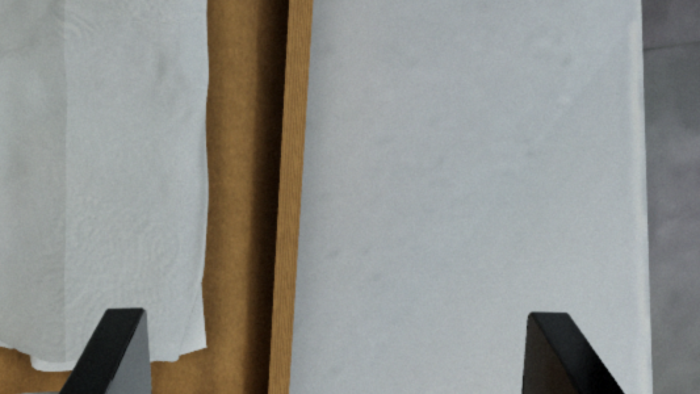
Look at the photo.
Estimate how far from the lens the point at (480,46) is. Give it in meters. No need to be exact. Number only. 0.33
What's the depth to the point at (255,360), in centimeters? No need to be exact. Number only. 36
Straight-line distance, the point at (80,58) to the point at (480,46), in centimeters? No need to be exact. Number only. 14
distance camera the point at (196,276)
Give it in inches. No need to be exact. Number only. 13
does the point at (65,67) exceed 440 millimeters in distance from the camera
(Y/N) N
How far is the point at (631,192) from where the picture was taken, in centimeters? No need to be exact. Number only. 35
